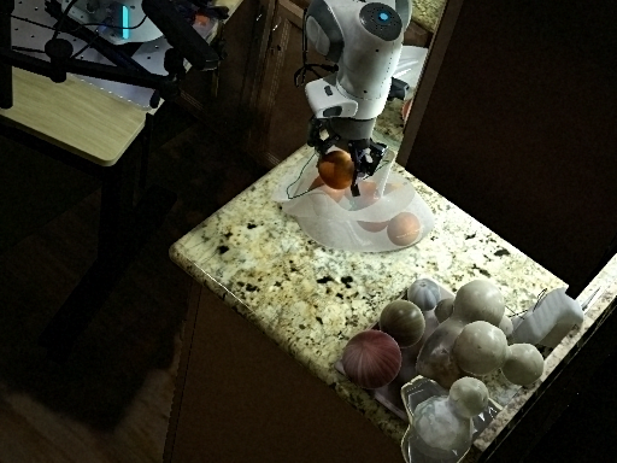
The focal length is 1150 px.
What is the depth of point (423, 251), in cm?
214.2
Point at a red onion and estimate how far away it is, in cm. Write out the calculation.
Pixel: (370, 351)
Edges: (342, 359), (401, 359)
Apparent size = 401 - 342 = 59 px
Real size ≈ 9.6 cm
Distance = focal length * real size / apparent size = 1150 * 9.6 / 59 = 187.1 cm
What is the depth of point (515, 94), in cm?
140.4
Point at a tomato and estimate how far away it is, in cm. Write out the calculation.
Pixel: (342, 166)
Edges: (328, 153), (345, 187)
Apparent size = sqrt((345 - 328)^2 + (187 - 153)^2) = 38 px
Real size ≈ 6.7 cm
Distance = focal length * real size / apparent size = 1150 * 6.7 / 38 = 202.8 cm
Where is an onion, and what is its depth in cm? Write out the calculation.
Pixel: (393, 315)
Edges: (384, 306), (420, 337)
Apparent size = sqrt((420 - 384)^2 + (337 - 306)^2) = 48 px
Real size ≈ 8.0 cm
Distance = focal length * real size / apparent size = 1150 * 8.0 / 48 = 191.7 cm
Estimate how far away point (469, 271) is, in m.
2.129
